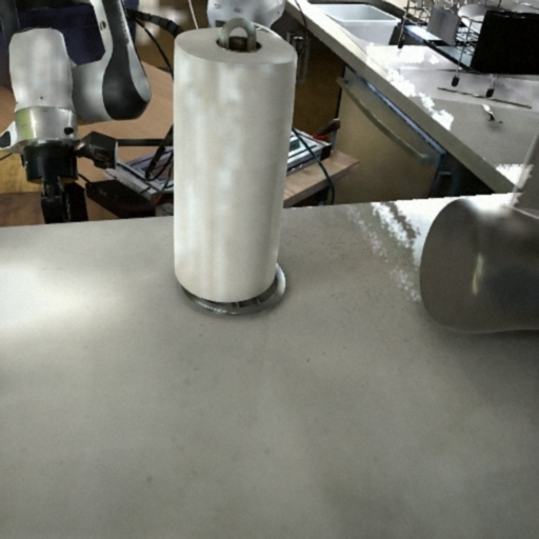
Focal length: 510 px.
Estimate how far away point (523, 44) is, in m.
1.240
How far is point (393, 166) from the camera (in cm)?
138.4
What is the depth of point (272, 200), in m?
0.540
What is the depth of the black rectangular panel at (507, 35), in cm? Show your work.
Actual size ≈ 11.5 cm
Edge pixels: (506, 60), (508, 11)
Size in pixels = √((508 - 506)² + (60 - 11)²) = 49 px
Distance = focal length · actual size / size in pixels = 510 · 11.5 / 49 = 119.7 cm
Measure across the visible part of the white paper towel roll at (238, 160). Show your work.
Actual size ≈ 11.6 cm
Edge pixels: (173, 160), (288, 160)
Size in pixels = 288 - 173 = 115 px
